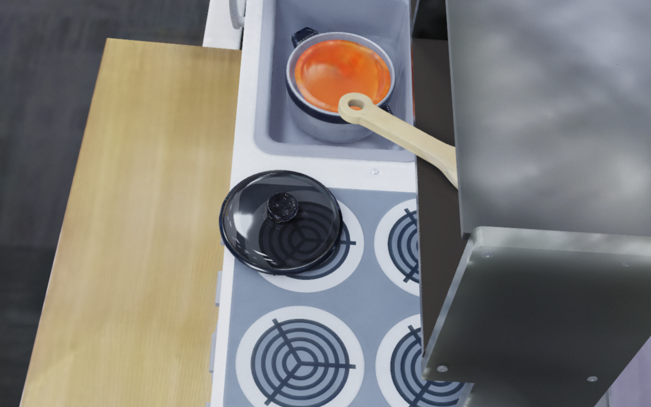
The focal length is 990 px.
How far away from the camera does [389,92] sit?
3.647 ft

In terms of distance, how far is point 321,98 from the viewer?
116.8 centimetres

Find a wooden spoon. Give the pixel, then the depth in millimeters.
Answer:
[410, 139], 782 millimeters

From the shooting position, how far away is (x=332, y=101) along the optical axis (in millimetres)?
1167

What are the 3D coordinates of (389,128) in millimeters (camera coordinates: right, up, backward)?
(51, 59, -786)

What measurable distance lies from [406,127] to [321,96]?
39.2 cm

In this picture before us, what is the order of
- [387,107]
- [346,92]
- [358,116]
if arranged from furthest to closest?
[346,92] > [387,107] > [358,116]

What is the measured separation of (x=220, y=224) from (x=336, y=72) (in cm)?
29.2

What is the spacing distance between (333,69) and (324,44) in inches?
1.49

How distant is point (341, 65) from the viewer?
3.860 feet

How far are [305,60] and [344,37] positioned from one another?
56mm

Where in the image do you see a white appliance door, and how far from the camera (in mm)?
(233, 5), 1280 mm

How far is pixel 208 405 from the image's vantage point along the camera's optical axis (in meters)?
0.935

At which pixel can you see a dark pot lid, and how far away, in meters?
(290,219), 0.971 meters

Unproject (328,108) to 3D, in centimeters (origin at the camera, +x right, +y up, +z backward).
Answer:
(0.4, 10.5, -109.8)

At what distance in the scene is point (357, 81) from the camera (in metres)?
1.178

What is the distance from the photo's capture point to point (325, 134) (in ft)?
3.686

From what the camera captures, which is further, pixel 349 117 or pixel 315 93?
pixel 315 93

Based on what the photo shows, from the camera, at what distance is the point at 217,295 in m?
1.003

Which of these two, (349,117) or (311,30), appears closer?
(349,117)
